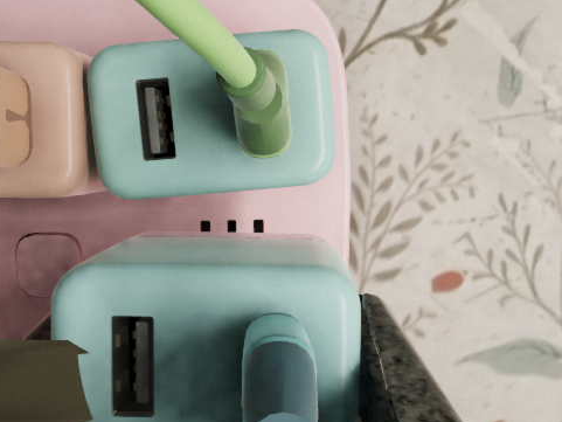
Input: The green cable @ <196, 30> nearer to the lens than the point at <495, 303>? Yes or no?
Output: Yes
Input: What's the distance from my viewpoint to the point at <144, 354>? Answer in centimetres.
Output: It's about 8.6 cm away.
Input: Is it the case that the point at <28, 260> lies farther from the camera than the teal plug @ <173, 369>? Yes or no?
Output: Yes
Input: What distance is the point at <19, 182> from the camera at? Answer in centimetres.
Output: About 11.1 cm.
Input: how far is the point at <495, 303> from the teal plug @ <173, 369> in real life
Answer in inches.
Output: Approximately 5.2 in.
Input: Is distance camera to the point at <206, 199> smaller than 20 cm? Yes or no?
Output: Yes
